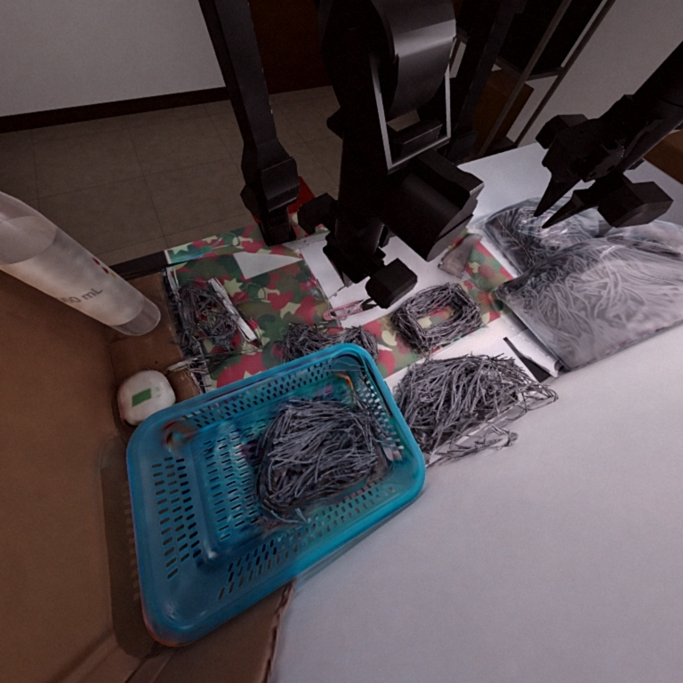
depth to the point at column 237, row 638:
175 millimeters
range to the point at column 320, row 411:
342 millimeters
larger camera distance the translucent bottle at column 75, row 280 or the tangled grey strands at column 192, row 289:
the tangled grey strands
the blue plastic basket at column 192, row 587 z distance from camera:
233 millimeters
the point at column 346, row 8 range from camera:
130 millimeters
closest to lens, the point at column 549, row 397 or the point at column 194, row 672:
the point at column 194, row 672
